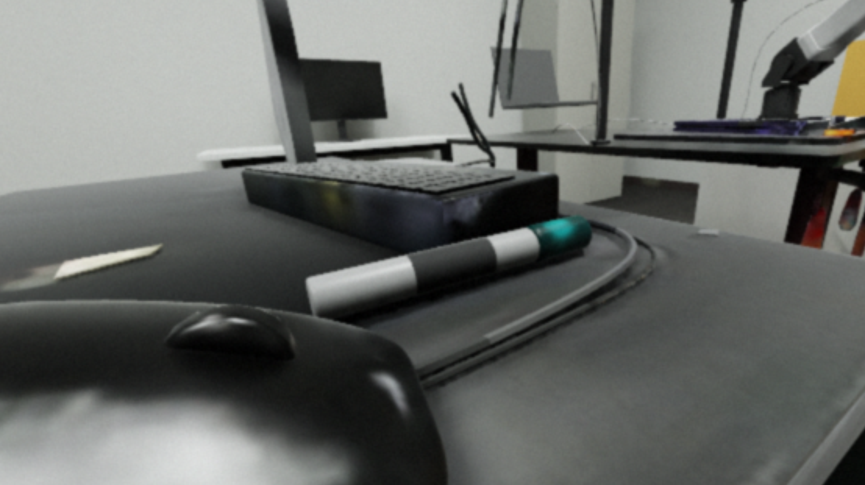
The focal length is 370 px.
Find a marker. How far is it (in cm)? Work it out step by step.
Location: (447, 264)
Edges: (445, 246), (455, 285)
Size in pixels = sqrt((455 - 445)^2 + (285 - 246)^2) = 40 px
Actual size: about 1.6 cm
Depth = focal length * actual size / size in pixels = 370 * 1.6 / 40 = 14.8 cm
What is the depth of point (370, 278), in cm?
12.7
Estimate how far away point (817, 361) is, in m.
0.096
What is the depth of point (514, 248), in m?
0.156
